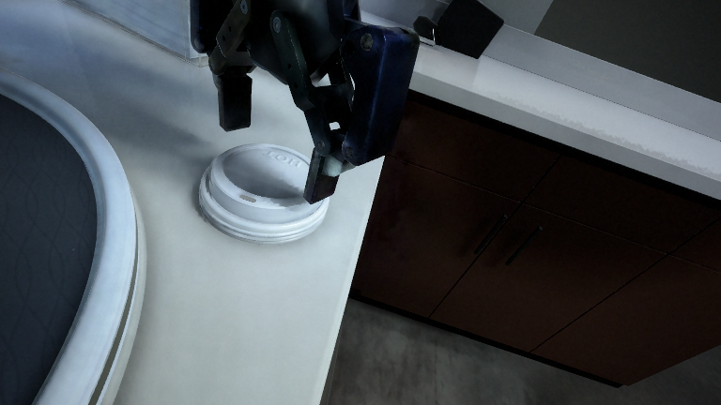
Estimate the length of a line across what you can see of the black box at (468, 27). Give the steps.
Real size ~ 17.2 cm
Edge pixels: (444, 11), (490, 43)
Size in the image = sqrt((490 - 444)**2 + (43 - 11)**2) = 56 px
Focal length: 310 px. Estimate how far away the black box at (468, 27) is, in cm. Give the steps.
Depth = focal length * real size / size in the image = 310 * 17.2 / 56 = 95.2 cm
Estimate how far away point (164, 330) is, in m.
0.147
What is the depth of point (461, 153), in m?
0.758
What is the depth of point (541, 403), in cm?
109.0
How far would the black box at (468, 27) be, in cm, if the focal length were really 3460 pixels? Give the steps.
Depth = focal length * real size / size in the image = 3460 * 17.2 / 56 = 1062.7 cm
